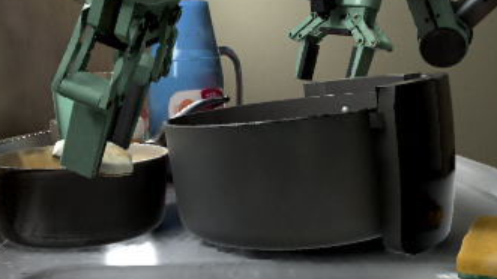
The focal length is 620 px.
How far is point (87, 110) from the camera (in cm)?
35.9
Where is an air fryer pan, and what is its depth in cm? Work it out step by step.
Location: (304, 165)
Opposite edges: (174, 183), (454, 159)
Apparent size = sqrt((454 - 174)**2 + (183 - 159)**2) = 281 px
True size ~ 22.0 cm
Distance = focal length * true size / apparent size = 620 * 22.0 / 281 = 48.5 cm
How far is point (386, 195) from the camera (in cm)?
45.2
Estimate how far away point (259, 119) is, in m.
0.67
